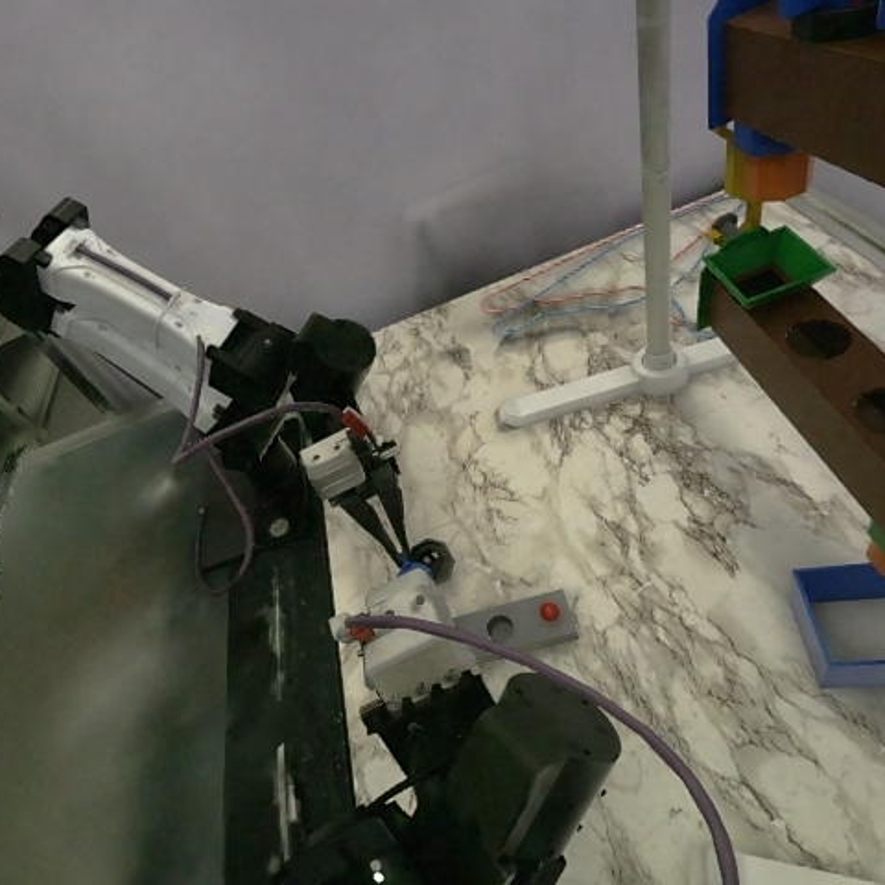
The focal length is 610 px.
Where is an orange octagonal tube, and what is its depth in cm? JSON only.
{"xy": [795, 172], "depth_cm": 35.5}
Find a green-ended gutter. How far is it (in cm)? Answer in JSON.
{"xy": [830, 391], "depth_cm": 36.9}
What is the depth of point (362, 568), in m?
0.684
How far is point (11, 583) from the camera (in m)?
0.879
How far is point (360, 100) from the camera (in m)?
0.782
